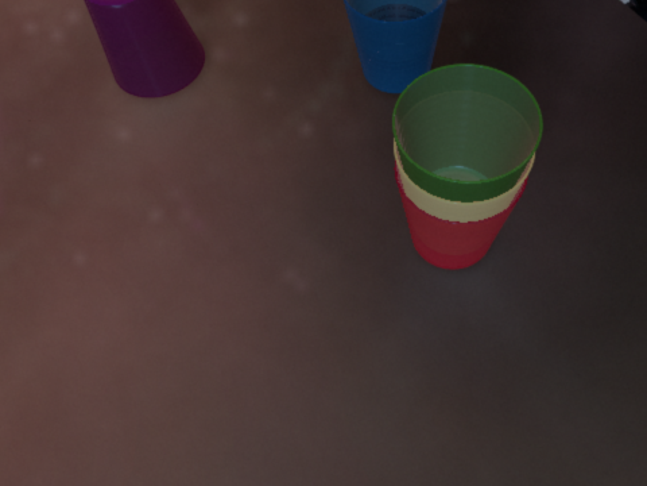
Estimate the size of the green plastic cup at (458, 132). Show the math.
Physical size ≈ 7.7 cm
Edges: (393, 132), (541, 132)
Size in the image = 541 − 393 = 148 px
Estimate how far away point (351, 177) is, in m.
0.443
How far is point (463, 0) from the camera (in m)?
0.526
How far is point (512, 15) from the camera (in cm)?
51.6
